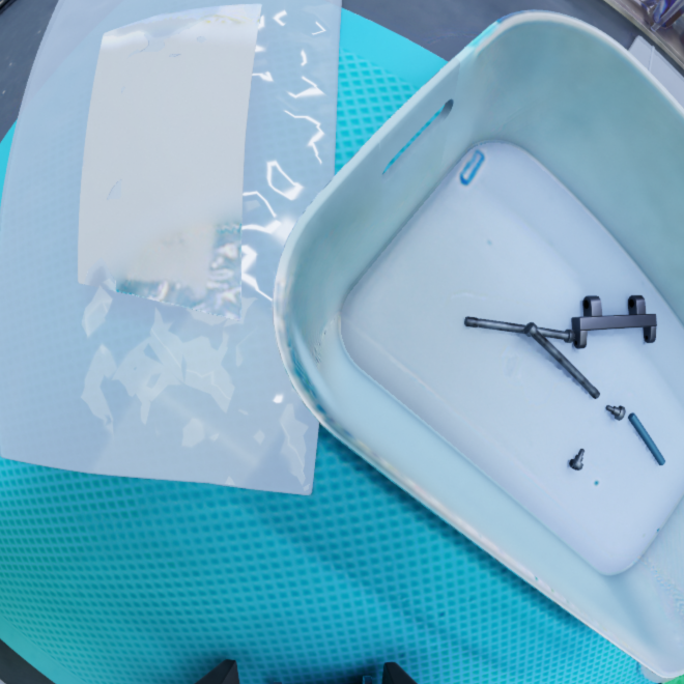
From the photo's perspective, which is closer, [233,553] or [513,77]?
[513,77]

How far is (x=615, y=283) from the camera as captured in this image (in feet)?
0.308

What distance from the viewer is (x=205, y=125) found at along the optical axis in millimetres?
84

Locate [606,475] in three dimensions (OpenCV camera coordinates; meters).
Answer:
(0.071, 0.033, 0.093)

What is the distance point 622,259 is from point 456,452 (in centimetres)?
6.8

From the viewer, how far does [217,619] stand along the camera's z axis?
0.301ft

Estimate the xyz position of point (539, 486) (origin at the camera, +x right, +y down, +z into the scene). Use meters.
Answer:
(0.049, 0.035, 0.092)

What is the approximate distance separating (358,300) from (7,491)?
0.113 m

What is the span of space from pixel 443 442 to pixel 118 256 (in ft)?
0.273

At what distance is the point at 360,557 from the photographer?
0.307ft

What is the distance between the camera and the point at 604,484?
0.304 feet

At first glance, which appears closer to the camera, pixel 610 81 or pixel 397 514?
pixel 610 81

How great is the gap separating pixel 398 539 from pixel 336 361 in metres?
0.050

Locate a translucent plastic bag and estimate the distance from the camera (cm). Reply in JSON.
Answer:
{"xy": [163, 150], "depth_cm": 8.4}

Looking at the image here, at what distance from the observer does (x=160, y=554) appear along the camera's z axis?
0.300 feet

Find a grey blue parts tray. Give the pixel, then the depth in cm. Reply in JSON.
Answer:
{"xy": [503, 181], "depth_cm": 9.3}

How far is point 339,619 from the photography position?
93mm

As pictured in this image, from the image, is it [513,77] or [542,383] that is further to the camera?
[542,383]

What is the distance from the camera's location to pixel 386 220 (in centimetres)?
7.9
